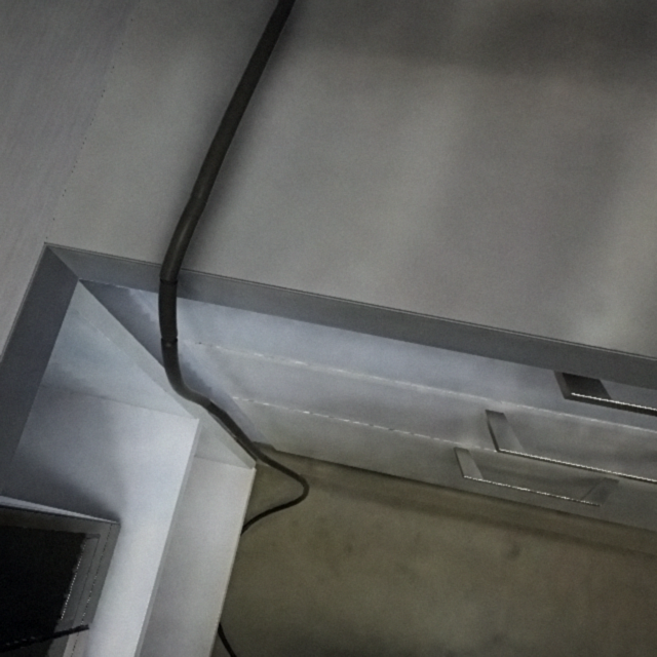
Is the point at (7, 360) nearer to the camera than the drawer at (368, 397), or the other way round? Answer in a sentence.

The point at (7, 360) is nearer.

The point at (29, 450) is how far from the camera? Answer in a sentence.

That's 27.4in.

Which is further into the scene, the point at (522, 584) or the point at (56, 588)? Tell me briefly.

Looks like the point at (522, 584).

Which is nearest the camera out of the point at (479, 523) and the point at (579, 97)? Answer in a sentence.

Pretty sure it's the point at (579, 97).

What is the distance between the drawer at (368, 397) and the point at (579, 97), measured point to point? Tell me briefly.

roughly 13.2in

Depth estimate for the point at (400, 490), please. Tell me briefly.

45.1in from the camera.

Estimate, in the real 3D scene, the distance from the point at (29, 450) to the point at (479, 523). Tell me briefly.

Just about 29.4in.

